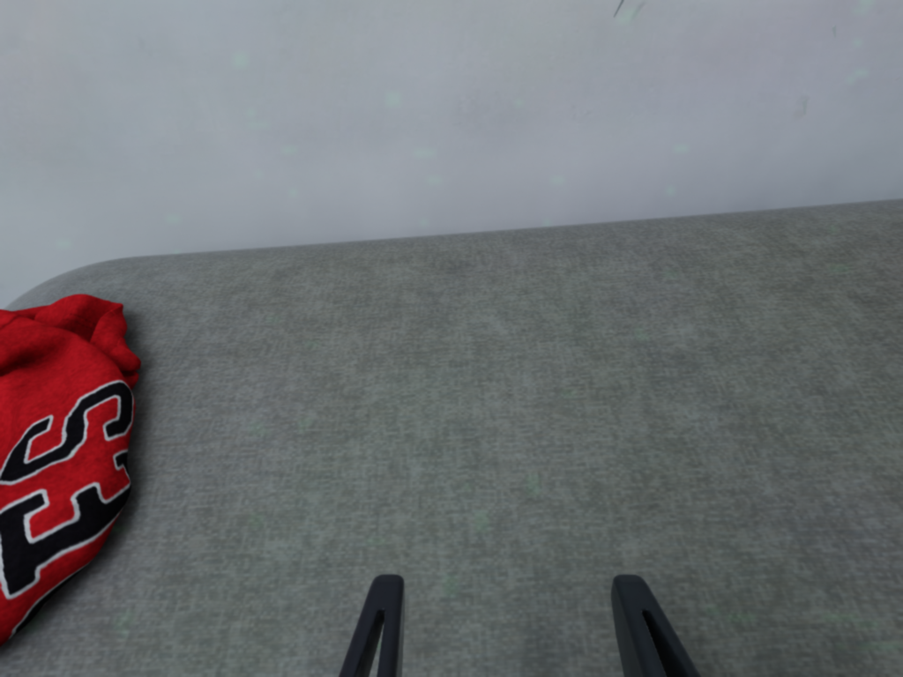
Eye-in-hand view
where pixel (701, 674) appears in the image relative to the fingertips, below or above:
Below
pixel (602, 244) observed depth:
353 mm
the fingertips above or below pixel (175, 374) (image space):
Below
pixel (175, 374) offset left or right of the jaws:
Left: 159 mm
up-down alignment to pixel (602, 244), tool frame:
Down: 16 mm
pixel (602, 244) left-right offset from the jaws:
Right: 88 mm
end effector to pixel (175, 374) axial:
167 mm
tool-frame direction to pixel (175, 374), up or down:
Down
